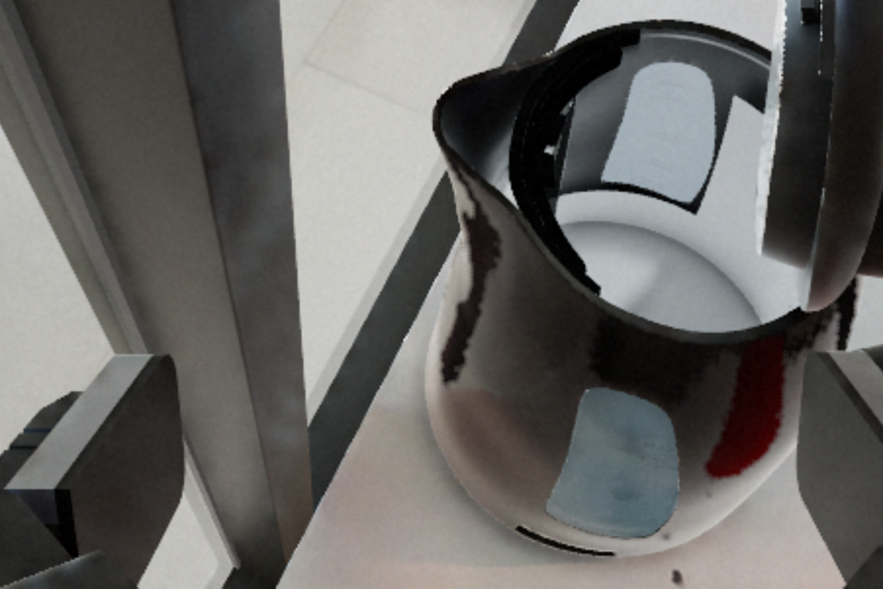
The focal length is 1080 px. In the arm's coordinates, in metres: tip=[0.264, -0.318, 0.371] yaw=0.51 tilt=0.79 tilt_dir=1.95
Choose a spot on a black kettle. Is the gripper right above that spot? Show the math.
Black kettle: pixel (656, 378)
Where the gripper would land: below the picture
Error right in the picture ~ 0.067 m
Error up in the picture ~ 0.056 m
Picture right, in the arm's axes = (cos(yaw), sin(yaw)) = (cos(0.51), sin(0.51)) = (0.873, 0.488)
Picture up, in the arm's axes = (-sin(yaw), cos(yaw)) = (-0.488, 0.873)
Move = error right * picture right + error up * picture up = 0.067 * (0.873, 0.488) + 0.056 * (-0.488, 0.873) = (0.031, 0.082) m
Target = tip + move = (0.264, -0.318) + (0.031, 0.082) = (0.295, -0.236) m
Length of the move = sqrt(0.031**2 + 0.082**2) = 0.088 m
Lined up (within 0.02 m)? 0.088 >= 0.02, so no
